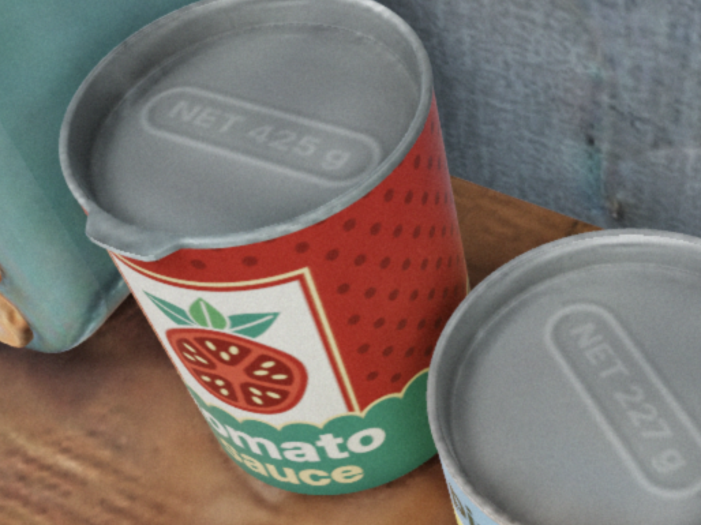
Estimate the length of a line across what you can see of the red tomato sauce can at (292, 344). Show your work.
Physical size ≈ 6.1 cm
Edge pixels: (191, 394), (464, 260)
Apparent size = √((464 - 191)² + (394 - 260)²) = 304 px
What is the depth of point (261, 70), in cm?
20.3
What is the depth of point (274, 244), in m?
0.17
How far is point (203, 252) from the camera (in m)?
0.17
